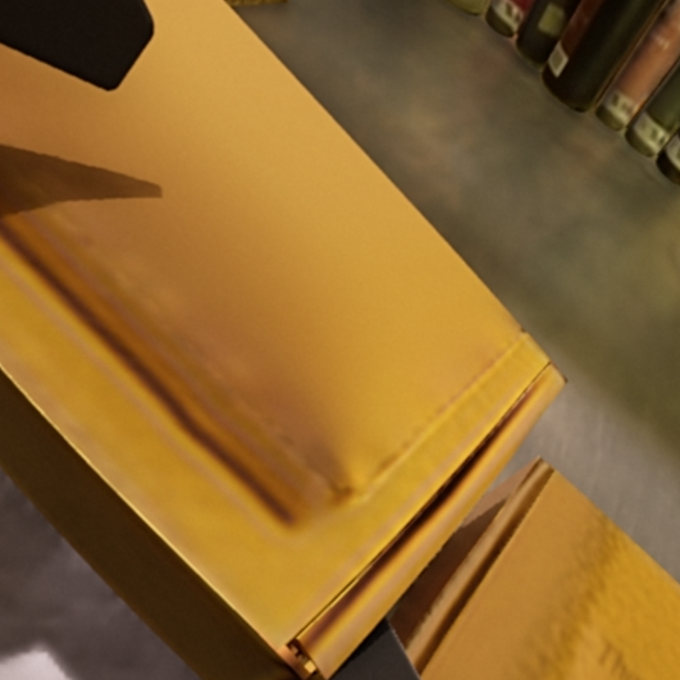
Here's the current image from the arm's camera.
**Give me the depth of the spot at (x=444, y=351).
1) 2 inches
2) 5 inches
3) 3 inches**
2) 5 inches

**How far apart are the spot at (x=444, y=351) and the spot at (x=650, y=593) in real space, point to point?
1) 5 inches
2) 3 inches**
1) 5 inches

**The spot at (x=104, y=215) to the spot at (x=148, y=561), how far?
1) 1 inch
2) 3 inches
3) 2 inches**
2) 3 inches

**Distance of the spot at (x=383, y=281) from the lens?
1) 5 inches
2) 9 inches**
1) 5 inches

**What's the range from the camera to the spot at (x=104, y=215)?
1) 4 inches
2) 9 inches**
1) 4 inches

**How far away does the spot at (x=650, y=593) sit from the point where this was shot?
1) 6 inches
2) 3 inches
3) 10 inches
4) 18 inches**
1) 6 inches

